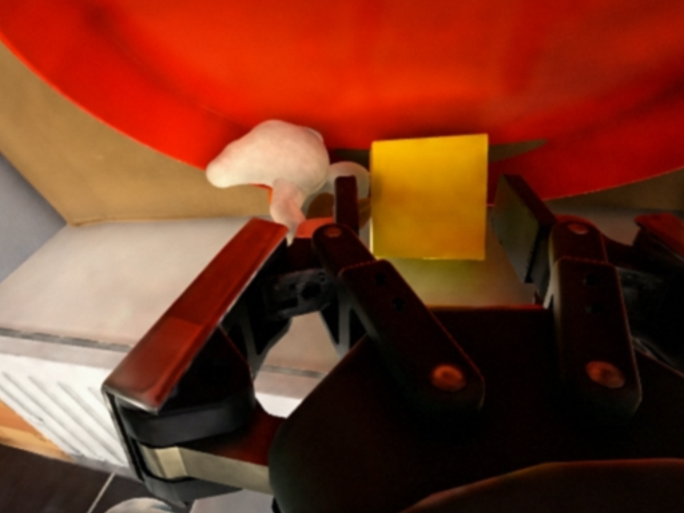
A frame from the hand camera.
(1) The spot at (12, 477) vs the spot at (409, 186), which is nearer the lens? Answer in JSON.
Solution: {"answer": "spot at (409, 186)"}
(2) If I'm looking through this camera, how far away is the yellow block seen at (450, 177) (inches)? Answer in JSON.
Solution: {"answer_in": 6.1}
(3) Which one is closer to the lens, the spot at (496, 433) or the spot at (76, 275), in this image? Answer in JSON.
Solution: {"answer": "spot at (496, 433)"}
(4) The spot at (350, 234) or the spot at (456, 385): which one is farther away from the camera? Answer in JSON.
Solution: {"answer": "spot at (350, 234)"}
